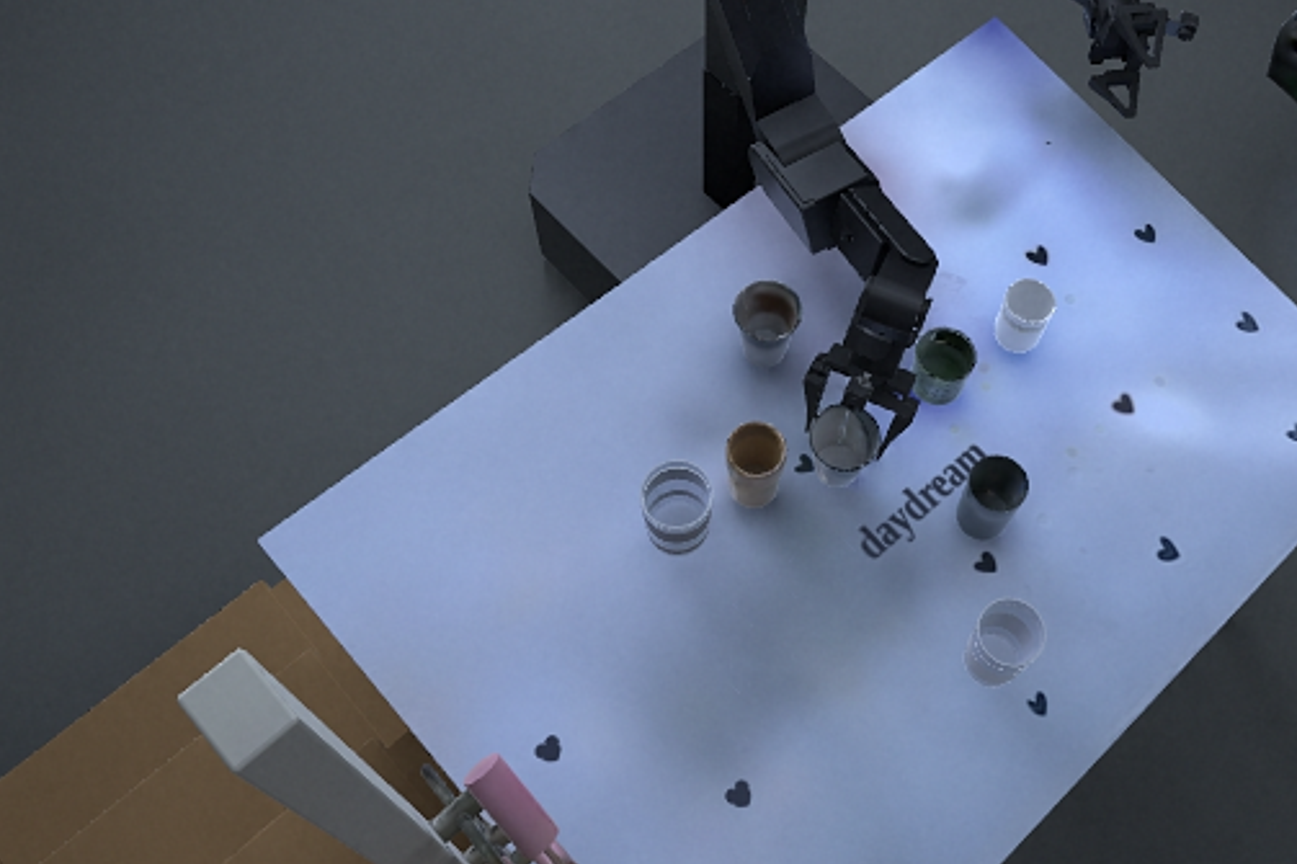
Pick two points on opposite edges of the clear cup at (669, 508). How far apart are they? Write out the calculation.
Real span ≈ 7.9 cm
Edges: (642, 508), (711, 508)
Apparent span = 711 − 642 = 69 px
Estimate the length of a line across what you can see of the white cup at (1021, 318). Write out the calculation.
Real span ≈ 10.0 cm
Edges: (1006, 350), (1040, 281)
Apparent span = √((1040 − 1006)² + (350 − 281)²) = 77 px
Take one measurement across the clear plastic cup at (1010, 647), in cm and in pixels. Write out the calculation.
Real span ≈ 7.1 cm
Edges: (974, 629), (1036, 660)
Apparent span = √((1036 − 974)² + (660 − 629)²) = 69 px
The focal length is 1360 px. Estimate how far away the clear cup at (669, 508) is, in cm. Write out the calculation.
Depth = focal length × real span ÷ apparent span = 1360 × 7.9 ÷ 69 = 155.7 cm
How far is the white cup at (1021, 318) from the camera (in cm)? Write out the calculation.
Depth = focal length × real span ÷ apparent span = 1360 × 10.0 ÷ 77 = 176.6 cm
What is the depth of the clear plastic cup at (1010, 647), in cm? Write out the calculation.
Depth = focal length × real span ÷ apparent span = 1360 × 7.1 ÷ 69 = 139.9 cm
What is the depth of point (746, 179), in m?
2.328
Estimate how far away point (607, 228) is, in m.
2.376
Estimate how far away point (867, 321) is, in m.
1.505
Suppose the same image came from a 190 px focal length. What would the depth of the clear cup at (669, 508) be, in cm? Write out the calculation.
Depth = focal length × real span ÷ apparent span = 190 × 7.9 ÷ 69 = 21.8 cm
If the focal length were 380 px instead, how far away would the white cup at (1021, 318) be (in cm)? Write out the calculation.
Depth = focal length × real span ÷ apparent span = 380 × 10.0 ÷ 77 = 49.4 cm
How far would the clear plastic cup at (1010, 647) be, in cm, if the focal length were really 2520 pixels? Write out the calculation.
Depth = focal length × real span ÷ apparent span = 2520 × 7.1 ÷ 69 = 259.3 cm
